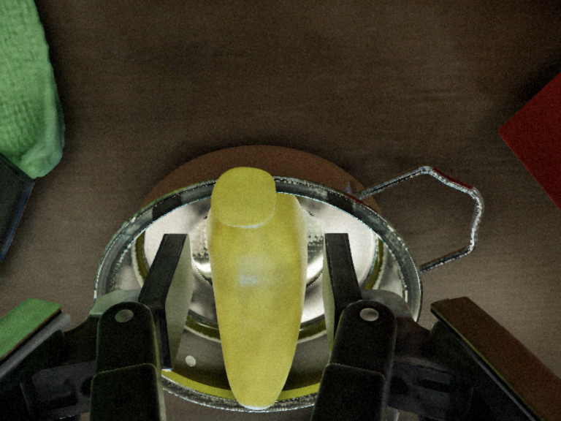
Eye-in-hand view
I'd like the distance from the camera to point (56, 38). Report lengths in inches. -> Around 5.7 in.
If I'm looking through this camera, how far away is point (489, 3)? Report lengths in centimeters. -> Estimated at 14.2 cm.
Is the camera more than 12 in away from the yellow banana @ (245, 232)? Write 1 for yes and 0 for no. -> 0
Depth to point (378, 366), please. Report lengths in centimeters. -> About 10.6 cm from the camera.
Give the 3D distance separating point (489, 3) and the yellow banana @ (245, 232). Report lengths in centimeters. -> Straight line: 8.9 cm.
